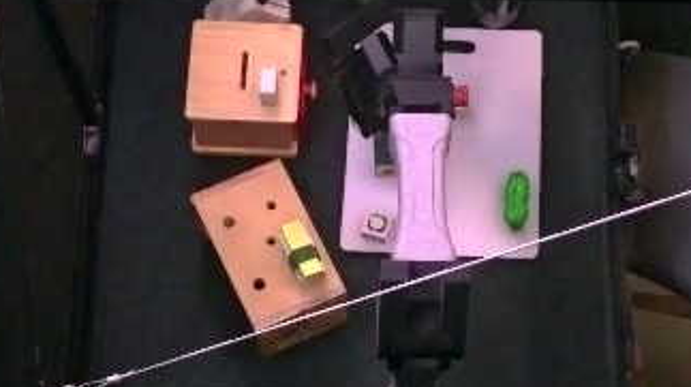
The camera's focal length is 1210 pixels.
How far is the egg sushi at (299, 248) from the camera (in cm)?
155.6
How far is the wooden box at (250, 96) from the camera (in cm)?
166.1
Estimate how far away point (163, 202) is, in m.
1.697
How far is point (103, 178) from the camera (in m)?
1.706
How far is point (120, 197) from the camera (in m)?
1.697
